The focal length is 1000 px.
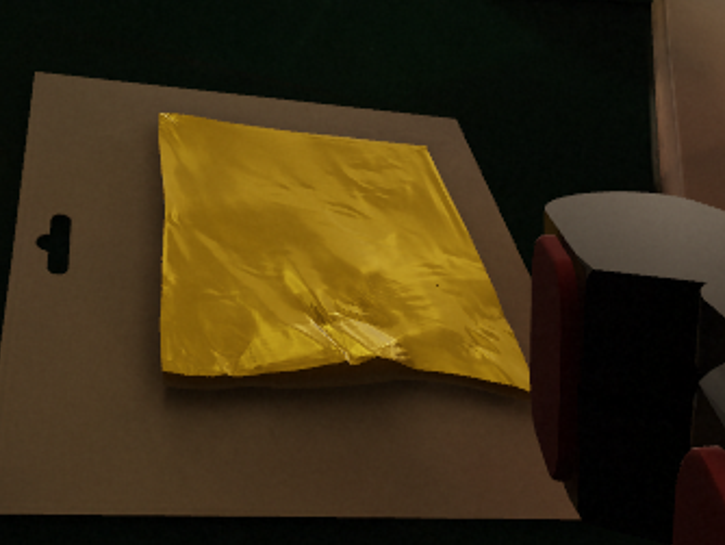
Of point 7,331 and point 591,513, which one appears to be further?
point 7,331

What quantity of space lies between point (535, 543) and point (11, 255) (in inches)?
6.47

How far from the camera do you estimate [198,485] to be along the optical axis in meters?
0.24

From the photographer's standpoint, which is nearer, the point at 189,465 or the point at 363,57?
the point at 189,465

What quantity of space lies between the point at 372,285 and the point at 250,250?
0.125 ft

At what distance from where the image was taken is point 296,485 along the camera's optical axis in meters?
0.24

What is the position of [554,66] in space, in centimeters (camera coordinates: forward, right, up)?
(47.4, 8.9, 9.6)

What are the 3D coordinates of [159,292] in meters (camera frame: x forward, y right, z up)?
(0.285, -0.059, -0.006)

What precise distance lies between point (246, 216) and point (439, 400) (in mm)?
85

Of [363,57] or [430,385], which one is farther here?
[363,57]

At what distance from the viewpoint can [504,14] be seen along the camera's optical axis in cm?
50.8

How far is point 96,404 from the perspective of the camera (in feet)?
0.81

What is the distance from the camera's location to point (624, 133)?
0.44 meters

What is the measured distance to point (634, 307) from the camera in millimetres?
132

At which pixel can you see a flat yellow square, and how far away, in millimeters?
(331, 274), 299 millimeters

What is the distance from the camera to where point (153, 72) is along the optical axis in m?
0.38

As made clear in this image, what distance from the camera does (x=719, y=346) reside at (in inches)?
4.38

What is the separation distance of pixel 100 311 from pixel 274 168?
9.2 cm
